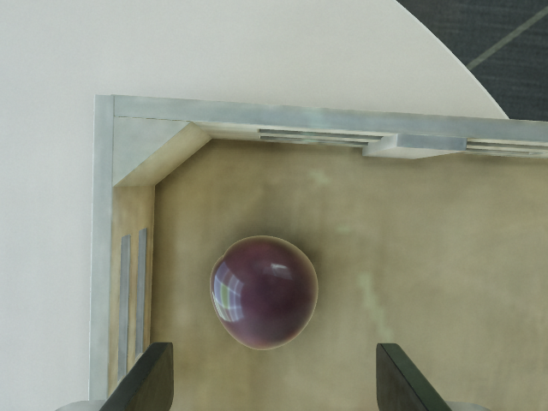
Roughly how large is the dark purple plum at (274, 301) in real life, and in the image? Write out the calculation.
Real span ≈ 5.1 cm
Edges: (225, 251), (302, 329)
Span in pixels = sqrt((302 - 225)^2 + (329 - 251)^2) = 110 px
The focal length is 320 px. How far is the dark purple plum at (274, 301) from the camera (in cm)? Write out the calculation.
Distance from the camera = focal length * real span / span in pixels = 320 * 5.1 / 110 = 14.8 cm
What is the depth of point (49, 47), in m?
0.183
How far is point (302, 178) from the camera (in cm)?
18.5
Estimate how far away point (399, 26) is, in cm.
18.5
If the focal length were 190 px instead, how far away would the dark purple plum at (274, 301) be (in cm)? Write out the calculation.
Distance from the camera = focal length * real span / span in pixels = 190 * 5.1 / 110 = 8.8 cm
